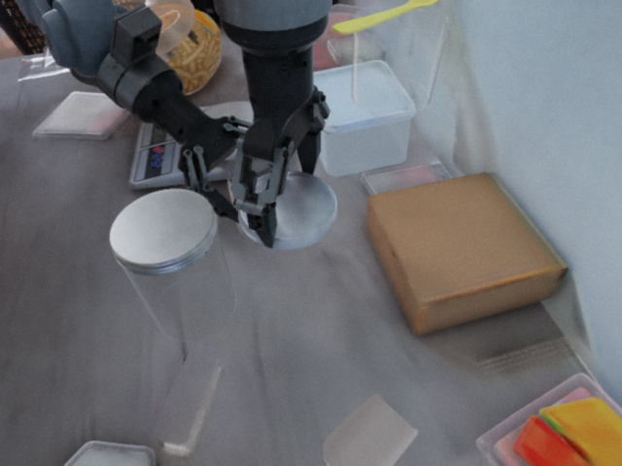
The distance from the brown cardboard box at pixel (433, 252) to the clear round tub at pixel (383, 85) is 0.204 m.
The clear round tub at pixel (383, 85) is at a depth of 0.519 m.
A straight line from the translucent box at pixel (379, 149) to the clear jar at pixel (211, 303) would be 0.310 m long.
